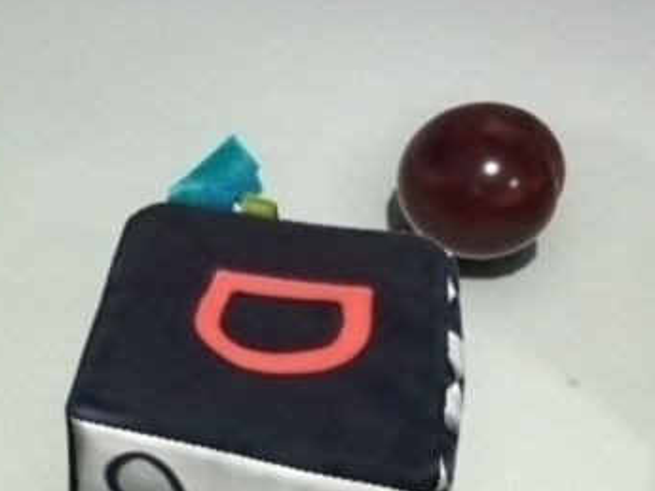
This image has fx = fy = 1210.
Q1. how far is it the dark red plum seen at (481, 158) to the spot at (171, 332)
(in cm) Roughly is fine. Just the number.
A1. 15

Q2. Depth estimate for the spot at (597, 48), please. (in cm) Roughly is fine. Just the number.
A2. 50

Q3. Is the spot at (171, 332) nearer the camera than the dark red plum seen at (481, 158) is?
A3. yes

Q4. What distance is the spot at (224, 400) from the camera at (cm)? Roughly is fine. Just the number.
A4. 25

